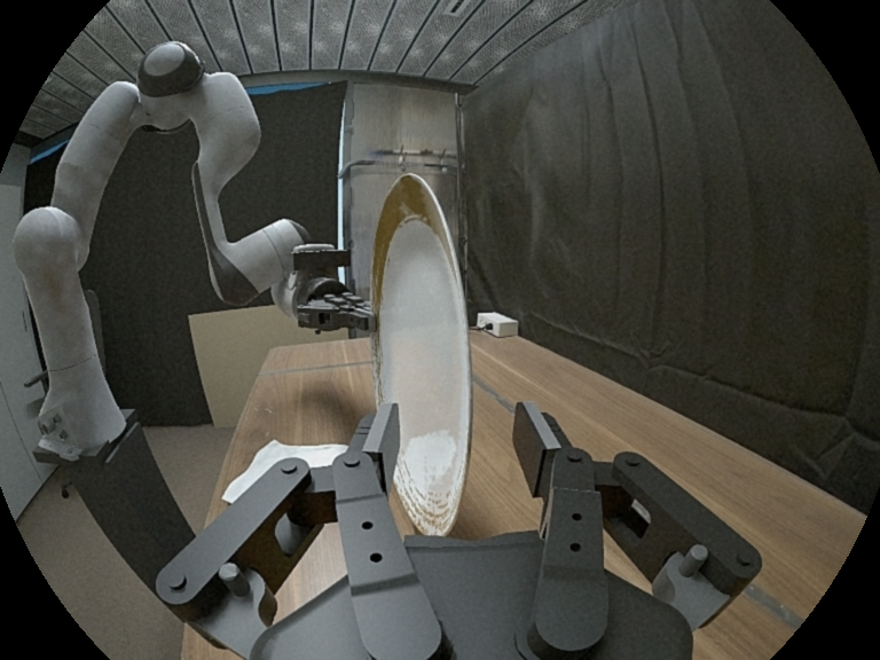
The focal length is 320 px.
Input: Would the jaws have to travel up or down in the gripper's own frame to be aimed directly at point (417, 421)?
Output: Down
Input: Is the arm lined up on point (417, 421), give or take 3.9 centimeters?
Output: No
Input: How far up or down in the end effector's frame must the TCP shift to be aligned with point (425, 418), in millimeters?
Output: Down 46 millimeters
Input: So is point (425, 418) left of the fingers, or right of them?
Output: Left
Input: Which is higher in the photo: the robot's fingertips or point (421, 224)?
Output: Point (421, 224)
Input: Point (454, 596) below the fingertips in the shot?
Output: Yes
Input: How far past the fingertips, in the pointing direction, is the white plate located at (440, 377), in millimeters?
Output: Approx. 63 millimeters
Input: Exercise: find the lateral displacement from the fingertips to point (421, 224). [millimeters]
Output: Left 20 millimeters
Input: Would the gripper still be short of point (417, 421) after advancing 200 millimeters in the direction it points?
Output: No
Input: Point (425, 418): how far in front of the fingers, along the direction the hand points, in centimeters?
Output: Approx. 8.6 centimeters
